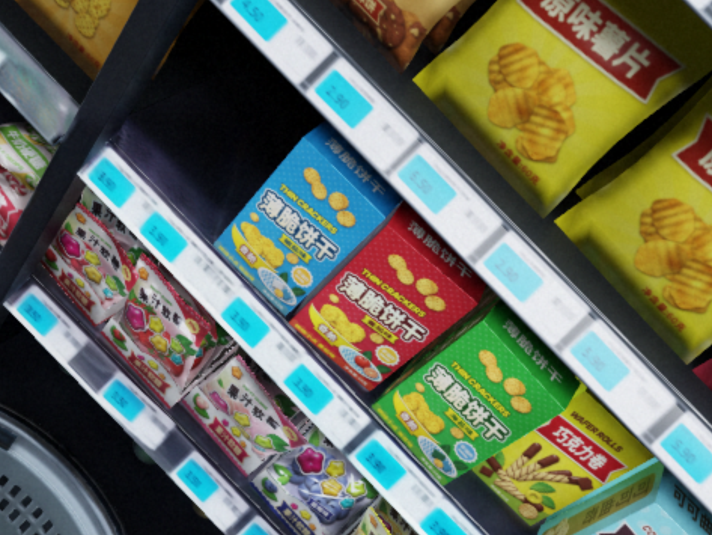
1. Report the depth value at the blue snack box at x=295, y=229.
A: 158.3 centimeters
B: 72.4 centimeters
B
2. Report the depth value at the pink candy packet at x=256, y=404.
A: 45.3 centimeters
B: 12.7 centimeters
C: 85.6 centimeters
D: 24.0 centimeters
C
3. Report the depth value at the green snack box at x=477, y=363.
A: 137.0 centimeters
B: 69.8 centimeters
B
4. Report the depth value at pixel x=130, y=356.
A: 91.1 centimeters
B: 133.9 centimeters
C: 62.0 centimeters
A
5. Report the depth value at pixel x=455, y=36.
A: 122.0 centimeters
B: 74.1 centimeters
B
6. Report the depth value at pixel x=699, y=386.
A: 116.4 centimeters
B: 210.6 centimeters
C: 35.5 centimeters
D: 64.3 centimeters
D
